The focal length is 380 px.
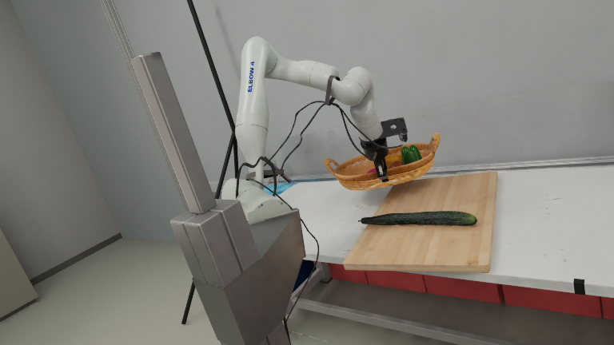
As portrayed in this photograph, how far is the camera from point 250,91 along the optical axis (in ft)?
3.41

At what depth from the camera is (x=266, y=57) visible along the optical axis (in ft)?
3.48

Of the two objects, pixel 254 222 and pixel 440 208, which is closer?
pixel 254 222

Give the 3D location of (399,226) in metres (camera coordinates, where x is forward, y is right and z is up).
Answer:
(1.102, 0.271, -0.158)

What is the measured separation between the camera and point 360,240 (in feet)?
3.57

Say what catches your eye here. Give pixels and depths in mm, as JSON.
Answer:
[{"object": "wooden cutting board", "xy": [409, 240], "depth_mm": 1007}, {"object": "dark green cucumber", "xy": [413, 219], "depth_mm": 1067}]

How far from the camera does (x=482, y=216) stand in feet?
3.33

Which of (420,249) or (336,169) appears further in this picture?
(336,169)

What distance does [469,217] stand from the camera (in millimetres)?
976

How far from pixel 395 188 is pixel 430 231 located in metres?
0.39

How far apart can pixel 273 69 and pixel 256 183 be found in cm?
35.6

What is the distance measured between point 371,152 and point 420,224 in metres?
0.25

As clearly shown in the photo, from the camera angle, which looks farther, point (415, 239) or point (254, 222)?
point (415, 239)

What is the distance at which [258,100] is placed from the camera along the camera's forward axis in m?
1.04

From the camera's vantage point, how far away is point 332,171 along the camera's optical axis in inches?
53.49

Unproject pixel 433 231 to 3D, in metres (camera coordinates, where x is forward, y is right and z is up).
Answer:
(1.018, 0.344, -0.159)

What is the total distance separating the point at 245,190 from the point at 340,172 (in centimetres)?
63.1

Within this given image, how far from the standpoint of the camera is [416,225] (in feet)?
3.53
